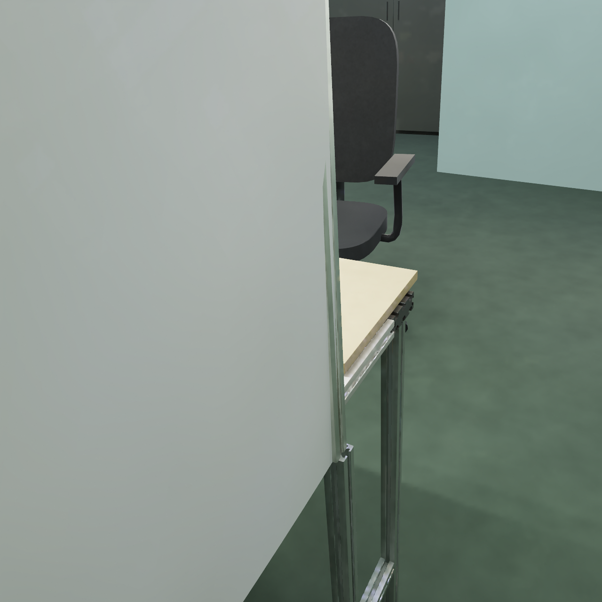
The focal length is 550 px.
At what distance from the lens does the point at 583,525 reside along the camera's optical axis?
1.354 metres

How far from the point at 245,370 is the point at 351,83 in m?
1.730

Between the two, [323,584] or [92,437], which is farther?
[323,584]

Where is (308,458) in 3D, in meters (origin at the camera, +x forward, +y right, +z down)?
(0.588, 0.008, 0.169)

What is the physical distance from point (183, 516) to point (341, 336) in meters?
0.265

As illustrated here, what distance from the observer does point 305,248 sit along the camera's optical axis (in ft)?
1.586

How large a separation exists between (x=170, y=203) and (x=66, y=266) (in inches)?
3.05

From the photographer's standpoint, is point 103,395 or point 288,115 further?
point 288,115

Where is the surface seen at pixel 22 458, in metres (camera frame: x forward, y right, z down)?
(0.264, -0.134, 0.076)

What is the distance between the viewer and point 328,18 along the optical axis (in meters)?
0.444

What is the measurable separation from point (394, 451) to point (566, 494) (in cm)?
76.9

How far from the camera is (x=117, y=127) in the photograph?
10.85 inches

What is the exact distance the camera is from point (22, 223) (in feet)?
0.790

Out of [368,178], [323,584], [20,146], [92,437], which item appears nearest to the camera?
[20,146]

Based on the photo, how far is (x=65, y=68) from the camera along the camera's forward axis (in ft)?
0.802

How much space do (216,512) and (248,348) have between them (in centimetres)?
13.3

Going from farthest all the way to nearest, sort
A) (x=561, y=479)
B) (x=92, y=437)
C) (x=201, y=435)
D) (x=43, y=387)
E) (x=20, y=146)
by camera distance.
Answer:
(x=561, y=479)
(x=201, y=435)
(x=92, y=437)
(x=43, y=387)
(x=20, y=146)

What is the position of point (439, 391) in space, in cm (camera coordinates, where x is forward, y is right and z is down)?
(184.0, 46.5, 30.2)

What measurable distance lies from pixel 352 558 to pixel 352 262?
451 mm

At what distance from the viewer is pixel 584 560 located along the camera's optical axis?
4.176 ft

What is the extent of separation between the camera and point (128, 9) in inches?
10.54

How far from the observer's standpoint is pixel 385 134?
1.950 metres

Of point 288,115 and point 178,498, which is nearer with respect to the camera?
point 178,498
